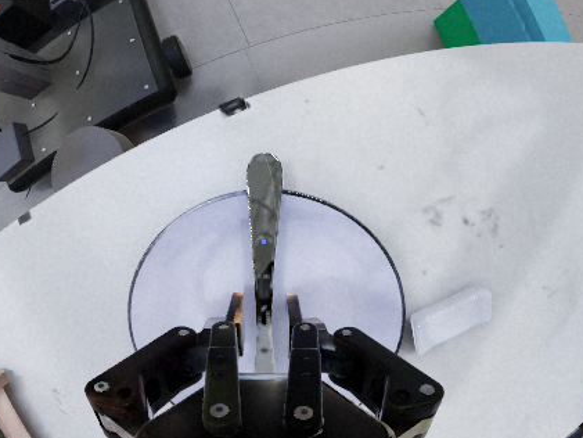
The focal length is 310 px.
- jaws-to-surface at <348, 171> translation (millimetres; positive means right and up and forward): 56, 80, 38
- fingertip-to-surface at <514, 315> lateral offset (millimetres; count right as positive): 235
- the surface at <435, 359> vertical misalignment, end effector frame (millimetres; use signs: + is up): -72
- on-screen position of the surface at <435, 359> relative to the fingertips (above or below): below
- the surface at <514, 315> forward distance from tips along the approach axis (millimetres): 27
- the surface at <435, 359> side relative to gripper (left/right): right
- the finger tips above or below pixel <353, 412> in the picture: above
